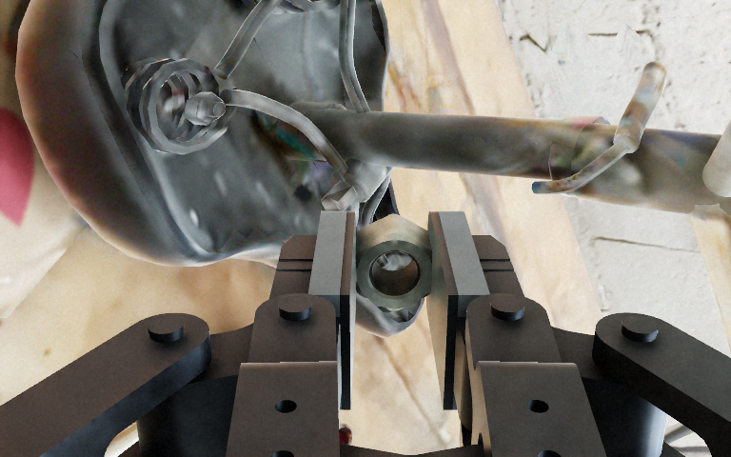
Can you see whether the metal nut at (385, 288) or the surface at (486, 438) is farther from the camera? metal nut at (385, 288)
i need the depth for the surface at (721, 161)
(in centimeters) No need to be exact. 26
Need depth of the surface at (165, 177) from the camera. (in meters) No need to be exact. 0.34
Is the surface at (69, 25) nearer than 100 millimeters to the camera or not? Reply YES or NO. NO
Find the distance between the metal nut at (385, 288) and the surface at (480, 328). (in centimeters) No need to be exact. 4
